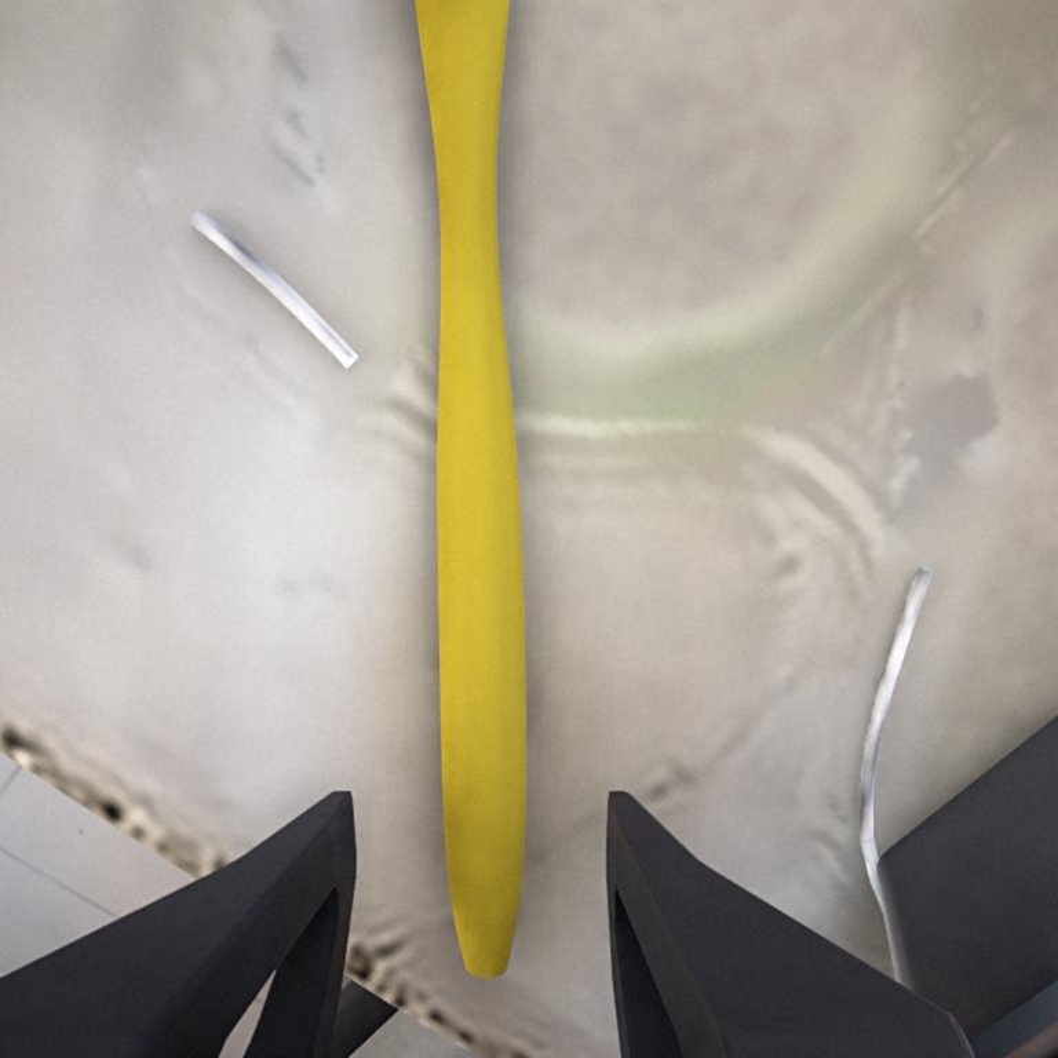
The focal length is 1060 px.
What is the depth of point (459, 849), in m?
0.157
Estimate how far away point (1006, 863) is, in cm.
14.4
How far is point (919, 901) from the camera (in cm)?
15.2
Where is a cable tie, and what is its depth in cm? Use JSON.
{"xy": [894, 650], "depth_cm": 15.6}
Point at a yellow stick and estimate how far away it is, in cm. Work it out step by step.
Location: (488, 860)
Opposite edges: (437, 489), (519, 487)
Apparent size = √((519 - 437)² + (489 - 487)²) = 82 px
True size ≈ 1.1 cm
Distance = focal length · true size / apparent size = 1060 · 1.1 / 82 = 14.2 cm
